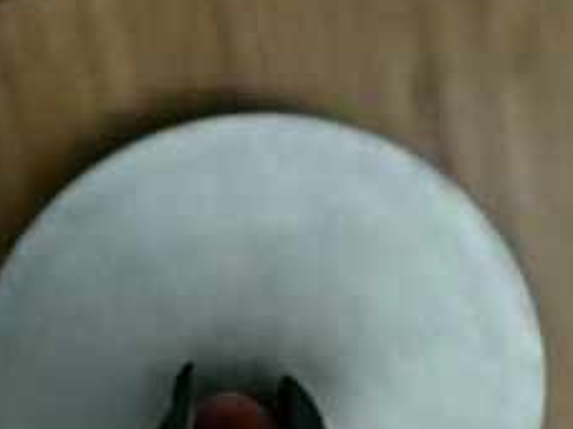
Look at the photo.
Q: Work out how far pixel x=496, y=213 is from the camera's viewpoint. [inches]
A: Somewhere near 7.0 inches.
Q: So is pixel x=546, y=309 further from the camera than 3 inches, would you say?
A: yep
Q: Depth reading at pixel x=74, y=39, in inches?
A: Maybe 6.5 inches.
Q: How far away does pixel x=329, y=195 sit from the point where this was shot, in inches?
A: The camera is 5.5 inches from pixel x=329, y=195.
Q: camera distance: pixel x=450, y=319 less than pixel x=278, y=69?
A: yep
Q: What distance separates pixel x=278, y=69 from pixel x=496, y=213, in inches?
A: Looks like 2.4 inches.
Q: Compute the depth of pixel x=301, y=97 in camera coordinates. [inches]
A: Roughly 6.7 inches.
